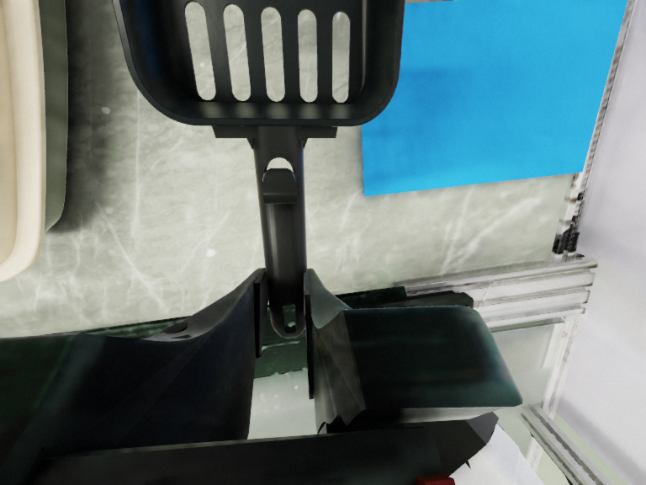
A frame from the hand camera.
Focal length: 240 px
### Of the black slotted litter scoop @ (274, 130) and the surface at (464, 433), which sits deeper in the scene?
Probably the surface at (464, 433).

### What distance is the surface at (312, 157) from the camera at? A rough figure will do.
Depth: 0.25 metres.

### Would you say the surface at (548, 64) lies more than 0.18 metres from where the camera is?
yes

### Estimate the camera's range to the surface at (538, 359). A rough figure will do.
I'd estimate 0.39 metres.

